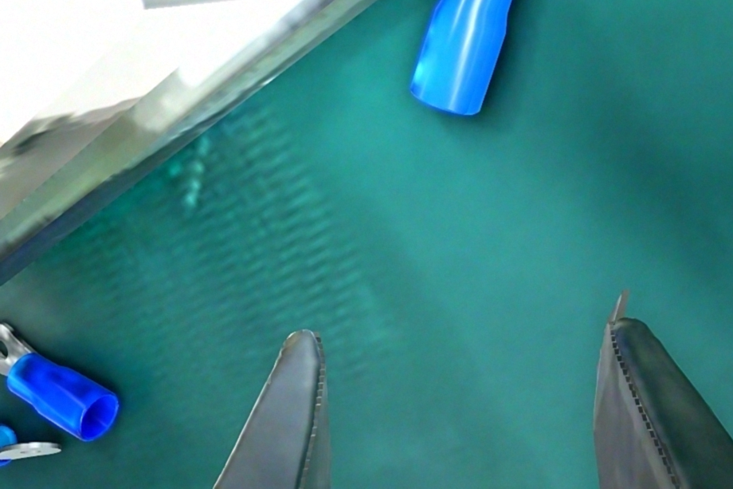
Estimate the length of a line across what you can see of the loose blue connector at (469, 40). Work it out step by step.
Real size ≈ 1.2 cm
Edges: (429, 27), (500, 50)
Apparent size = sqrt((500 - 429)^2 + (50 - 27)^2) = 75 px
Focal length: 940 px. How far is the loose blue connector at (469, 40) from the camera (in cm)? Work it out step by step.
Distance from the camera = focal length * real size / apparent size = 940 * 1.2 / 75 = 15.0 cm
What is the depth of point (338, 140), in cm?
17.6
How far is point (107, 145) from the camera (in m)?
0.180
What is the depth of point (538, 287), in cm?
16.7
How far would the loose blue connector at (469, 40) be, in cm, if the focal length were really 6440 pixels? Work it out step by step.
Distance from the camera = focal length * real size / apparent size = 6440 * 1.2 / 75 = 103.0 cm
